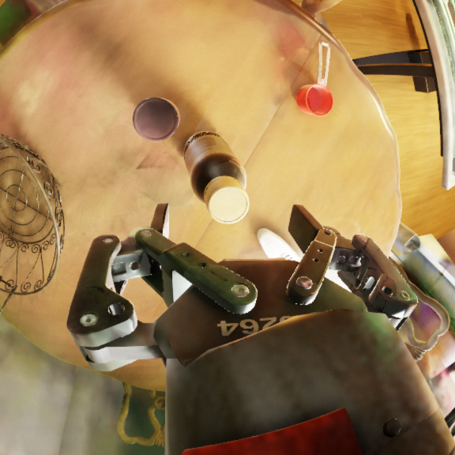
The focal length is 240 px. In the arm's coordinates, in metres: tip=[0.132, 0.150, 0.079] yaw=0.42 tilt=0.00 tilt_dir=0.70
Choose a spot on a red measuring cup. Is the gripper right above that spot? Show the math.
Red measuring cup: pixel (316, 104)
Going straight down, the gripper lands at: (225, 205)
Gap right in the image: about 0.181 m
Gap up in the image: about 0.093 m
Image right, in the arm's axes = (cos(yaw), sin(yaw)) = (cos(0.42), sin(0.42)) = (0.913, 0.408)
Image up, in the arm's axes = (-sin(yaw), cos(yaw)) = (-0.408, 0.913)
Move = gap right * image right + gap up * image up = 0.181 * (0.913, 0.408) + 0.093 * (-0.408, 0.913) = (0.127, 0.159) m
Goal = tip + move = (0.132, 0.150) + (0.127, 0.159) = (0.259, 0.309) m
Length of the move = sqrt(0.127^2 + 0.159^2) = 0.203 m
Lined up (within 0.02 m)? 0.203 >= 0.02, so no
